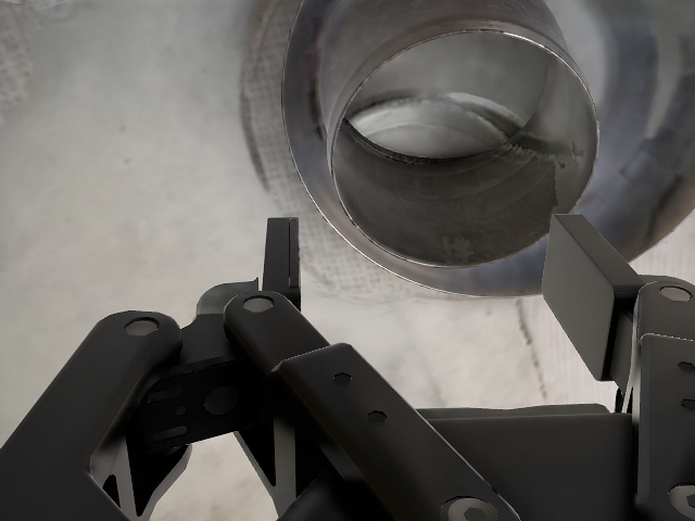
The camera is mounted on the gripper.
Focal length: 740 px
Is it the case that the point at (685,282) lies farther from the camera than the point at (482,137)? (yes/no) No.
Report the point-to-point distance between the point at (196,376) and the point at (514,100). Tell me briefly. Roughly 33.4 centimetres in a straight line.
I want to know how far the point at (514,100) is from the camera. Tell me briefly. About 41.1 centimetres from the camera.
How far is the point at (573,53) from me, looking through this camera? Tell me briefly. It's roughly 42.5 centimetres from the lens.
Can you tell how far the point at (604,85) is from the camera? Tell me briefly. 43.3 centimetres or so.
